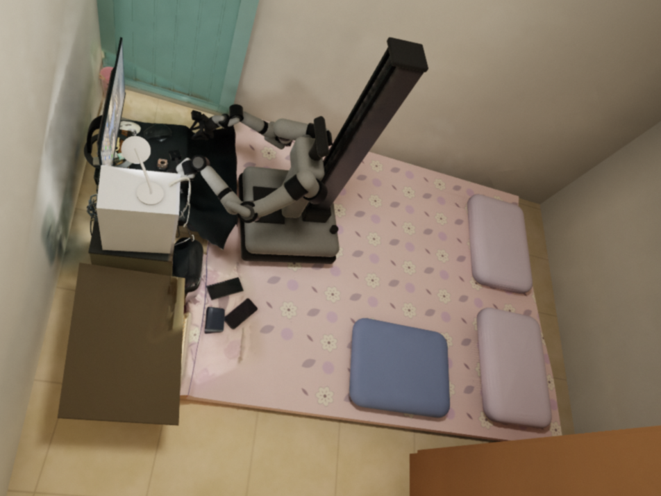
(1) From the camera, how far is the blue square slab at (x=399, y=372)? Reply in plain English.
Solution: The depth of the blue square slab at (x=399, y=372) is 2.31 m.
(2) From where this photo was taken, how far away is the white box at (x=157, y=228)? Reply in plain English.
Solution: In this image, the depth of the white box at (x=157, y=228) is roughly 1.75 m.
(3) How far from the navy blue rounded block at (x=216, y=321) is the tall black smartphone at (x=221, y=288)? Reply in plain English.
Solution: The segment joining the tall black smartphone at (x=221, y=288) and the navy blue rounded block at (x=216, y=321) has a length of 0.17 m.
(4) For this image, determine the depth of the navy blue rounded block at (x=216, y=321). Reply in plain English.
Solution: The depth of the navy blue rounded block at (x=216, y=321) is 2.15 m.
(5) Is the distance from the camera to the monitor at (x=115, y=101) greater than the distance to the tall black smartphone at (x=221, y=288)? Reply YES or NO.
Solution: NO
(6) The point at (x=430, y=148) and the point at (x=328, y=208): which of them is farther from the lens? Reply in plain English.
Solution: In terms of distance to the camera, between the point at (x=430, y=148) and the point at (x=328, y=208) the larger belongs to the point at (x=430, y=148).
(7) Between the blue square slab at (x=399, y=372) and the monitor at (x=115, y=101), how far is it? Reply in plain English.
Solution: A straight line from the monitor at (x=115, y=101) to the blue square slab at (x=399, y=372) would be 1.74 m long.
